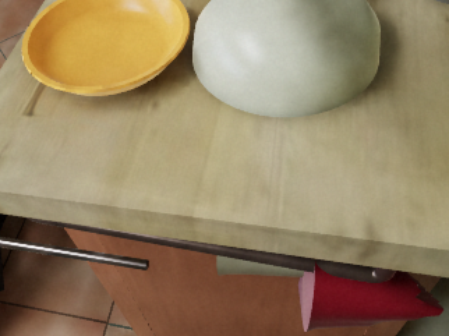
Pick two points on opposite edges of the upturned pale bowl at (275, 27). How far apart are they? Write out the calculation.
Real size ≈ 17.4 cm
Edges: (193, 39), (380, 39)
Apparent size = 380 − 193 = 187 px
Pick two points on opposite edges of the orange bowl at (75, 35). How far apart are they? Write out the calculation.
Real size ≈ 18.0 cm
Edges: (23, 39), (187, 39)
Apparent size = 187 − 23 = 164 px
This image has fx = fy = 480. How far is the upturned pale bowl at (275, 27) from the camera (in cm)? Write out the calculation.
Distance from the camera = focal length × real size ÷ apparent size = 480 × 17.4 ÷ 187 = 44.7 cm
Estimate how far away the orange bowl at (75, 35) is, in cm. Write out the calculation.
Distance from the camera = focal length × real size ÷ apparent size = 480 × 18.0 ÷ 164 = 52.7 cm
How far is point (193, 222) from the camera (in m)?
0.405
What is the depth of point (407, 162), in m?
0.404
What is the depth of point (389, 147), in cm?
41.6
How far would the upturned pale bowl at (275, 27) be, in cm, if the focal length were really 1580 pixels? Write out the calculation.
Distance from the camera = focal length × real size ÷ apparent size = 1580 × 17.4 ÷ 187 = 147.0 cm
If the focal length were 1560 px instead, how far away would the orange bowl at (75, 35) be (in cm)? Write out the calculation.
Distance from the camera = focal length × real size ÷ apparent size = 1560 × 18.0 ÷ 164 = 171.2 cm
